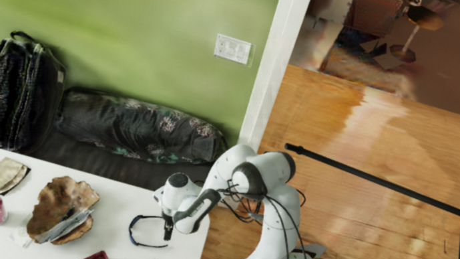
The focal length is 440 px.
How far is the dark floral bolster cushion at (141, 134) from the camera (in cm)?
228.3
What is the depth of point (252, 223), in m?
2.80
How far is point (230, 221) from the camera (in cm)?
277.4
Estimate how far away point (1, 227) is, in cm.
170.8
